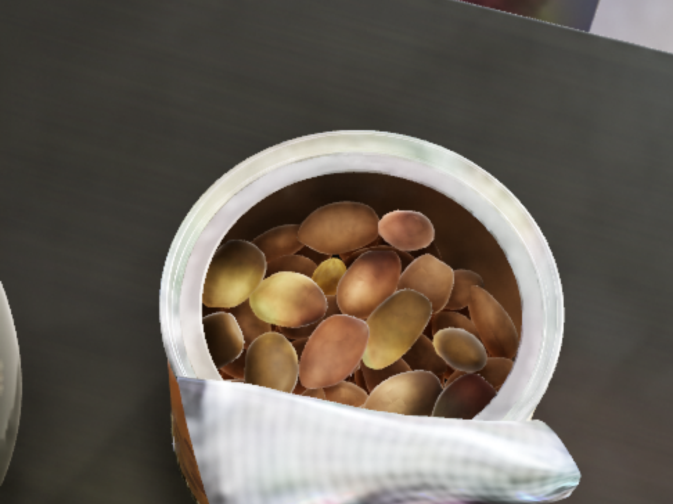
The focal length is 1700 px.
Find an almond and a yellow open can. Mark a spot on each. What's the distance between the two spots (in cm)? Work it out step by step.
Almond: at (411, 225), depth ≈ 38.1 cm
Yellow open can: at (287, 474), depth ≈ 32.7 cm
Offset across the image ≈ 5.5 cm
Depth offset = 38.1 − 32.7 = 5.4 cm
Distance = √(offset across the image² + depth offset²) = √(5.5² + 5.4²) = 7.7 cm
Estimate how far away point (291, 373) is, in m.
0.376
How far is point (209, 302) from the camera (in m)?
0.380
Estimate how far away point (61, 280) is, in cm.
42.2
